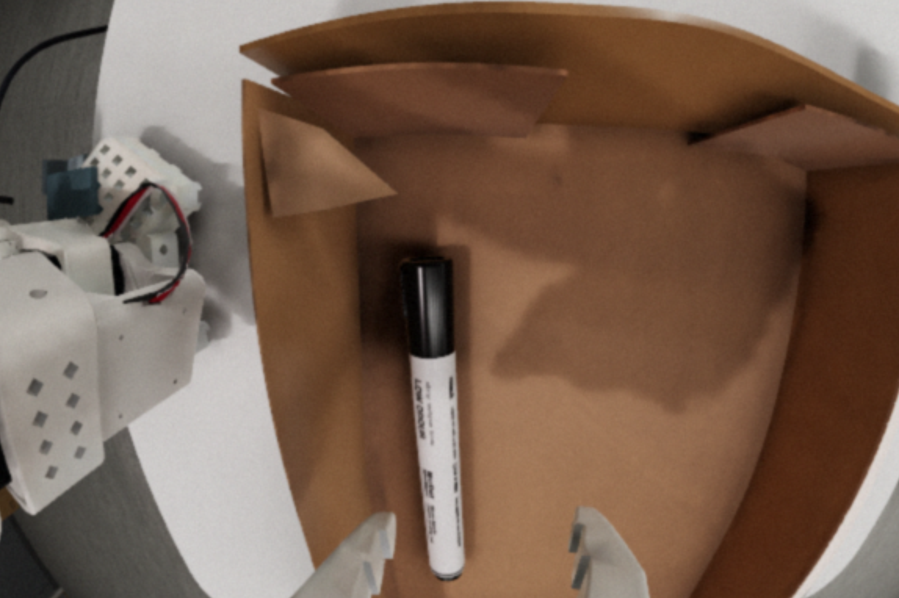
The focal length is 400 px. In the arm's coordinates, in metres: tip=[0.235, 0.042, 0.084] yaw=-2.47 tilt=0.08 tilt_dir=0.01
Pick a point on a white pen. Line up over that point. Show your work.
White pen: pixel (445, 522)
Spot straight below the gripper: (462, 403)
Gap right in the image: about -0.005 m
Gap up in the image: about -0.047 m
Image right, in the arm's axes = (cos(yaw), sin(yaw)) = (cos(-2.47), sin(-2.47)) = (-0.783, -0.622)
Image up, in the arm's axes = (-sin(yaw), cos(yaw)) = (0.622, -0.783)
Move = gap right * image right + gap up * image up = -0.005 * (-0.783, -0.622) + (-0.047) * (0.622, -0.783) = (-0.025, 0.040) m
Target = tip + move = (0.235, 0.042) + (-0.025, 0.040) = (0.210, 0.082) m
Length of the move = sqrt((-0.025)^2 + 0.040^2) = 0.047 m
Already lined up (within 0.02 m)? 0.047 >= 0.02, so no
